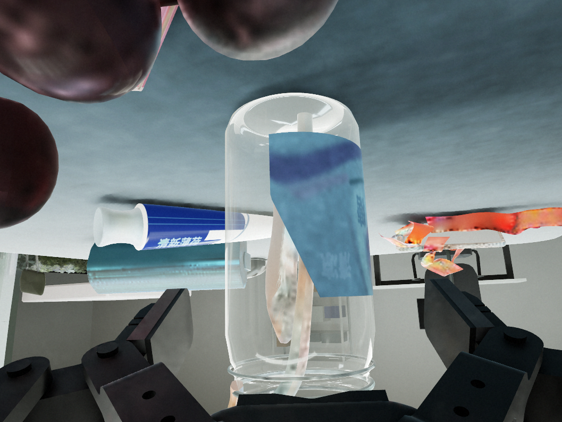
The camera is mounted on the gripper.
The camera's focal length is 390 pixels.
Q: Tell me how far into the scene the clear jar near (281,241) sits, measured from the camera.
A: 13.1 centimetres
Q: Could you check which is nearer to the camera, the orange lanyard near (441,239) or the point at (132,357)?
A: the point at (132,357)
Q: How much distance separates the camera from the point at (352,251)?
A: 13.6 centimetres
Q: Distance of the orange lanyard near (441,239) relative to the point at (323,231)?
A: 28.8 centimetres
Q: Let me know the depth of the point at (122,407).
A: 7.2 centimetres
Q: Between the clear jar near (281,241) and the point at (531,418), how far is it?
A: 8.1 centimetres
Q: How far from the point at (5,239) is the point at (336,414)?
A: 48.3 centimetres
